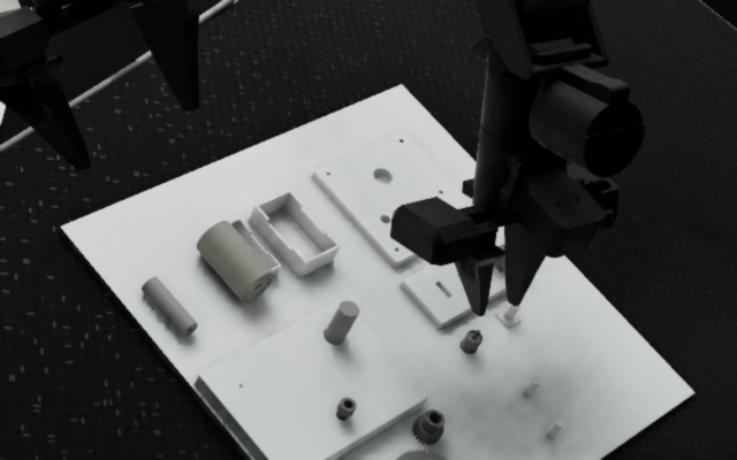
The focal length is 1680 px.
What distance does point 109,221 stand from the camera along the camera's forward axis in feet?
4.28

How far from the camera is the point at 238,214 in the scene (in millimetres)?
1357

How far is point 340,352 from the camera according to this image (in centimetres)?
128.3

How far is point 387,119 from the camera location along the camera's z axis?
149.1cm

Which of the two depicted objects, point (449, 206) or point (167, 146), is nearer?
point (449, 206)

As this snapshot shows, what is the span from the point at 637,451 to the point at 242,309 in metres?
0.34

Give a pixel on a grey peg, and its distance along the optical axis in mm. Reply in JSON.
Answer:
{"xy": [340, 329], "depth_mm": 1272}

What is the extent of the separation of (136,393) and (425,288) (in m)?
0.27

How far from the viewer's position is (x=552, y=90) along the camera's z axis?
119.4 cm

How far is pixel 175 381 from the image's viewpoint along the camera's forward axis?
48.77 inches

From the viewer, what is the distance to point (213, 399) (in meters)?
1.22

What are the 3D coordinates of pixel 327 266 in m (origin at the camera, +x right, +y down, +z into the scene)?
(-0.033, 0.029, 1.354)

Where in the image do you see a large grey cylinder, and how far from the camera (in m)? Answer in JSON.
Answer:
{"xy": [223, 243], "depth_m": 1.290}

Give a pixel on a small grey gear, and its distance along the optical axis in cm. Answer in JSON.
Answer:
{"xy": [434, 427], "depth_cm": 126.0}

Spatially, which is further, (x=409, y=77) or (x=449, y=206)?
(x=409, y=77)

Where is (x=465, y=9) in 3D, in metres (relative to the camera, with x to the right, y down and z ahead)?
(0.095, -0.216, 1.640)

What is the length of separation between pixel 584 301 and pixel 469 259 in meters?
0.21

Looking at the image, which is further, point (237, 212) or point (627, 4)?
point (627, 4)

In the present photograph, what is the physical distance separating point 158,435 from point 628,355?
1.386 feet

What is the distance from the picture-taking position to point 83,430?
1185 millimetres
